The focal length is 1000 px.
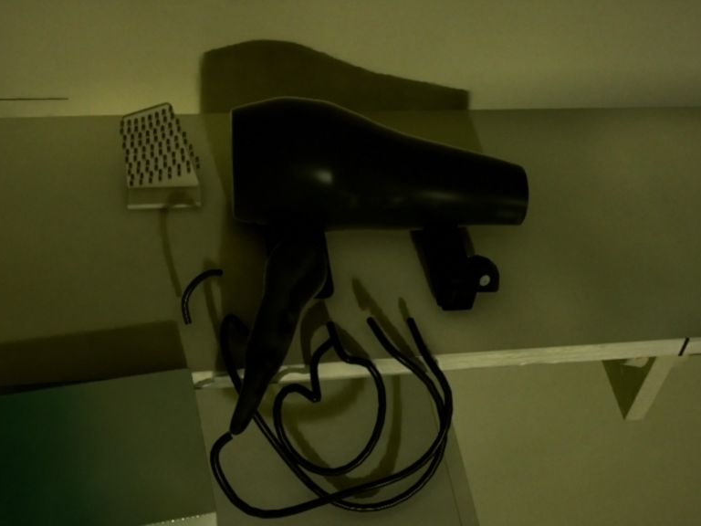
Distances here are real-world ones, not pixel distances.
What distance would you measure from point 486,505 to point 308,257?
838 mm

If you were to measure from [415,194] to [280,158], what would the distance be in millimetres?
105

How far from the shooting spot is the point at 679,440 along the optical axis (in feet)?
4.47

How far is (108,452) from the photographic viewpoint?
605 mm

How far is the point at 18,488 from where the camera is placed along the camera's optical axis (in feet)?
1.92

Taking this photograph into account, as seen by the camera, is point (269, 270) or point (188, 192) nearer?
point (269, 270)

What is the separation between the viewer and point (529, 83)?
89.4 cm

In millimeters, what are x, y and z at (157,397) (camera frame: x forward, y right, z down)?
(637, -123, 86)

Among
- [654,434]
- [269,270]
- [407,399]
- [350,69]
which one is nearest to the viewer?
[269,270]

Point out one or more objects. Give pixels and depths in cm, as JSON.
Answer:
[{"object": "brush", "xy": [157, 139], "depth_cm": 75.3}]

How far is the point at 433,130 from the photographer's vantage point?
880 mm

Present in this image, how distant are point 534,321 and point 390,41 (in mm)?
275

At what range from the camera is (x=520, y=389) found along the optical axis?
1.23 metres

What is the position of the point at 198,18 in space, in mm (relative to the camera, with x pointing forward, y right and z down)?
(803, -122, -196)

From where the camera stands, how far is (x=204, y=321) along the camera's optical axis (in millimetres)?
705

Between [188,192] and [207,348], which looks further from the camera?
[188,192]

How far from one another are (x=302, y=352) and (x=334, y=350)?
2.2cm

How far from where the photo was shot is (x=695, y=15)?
2.839ft
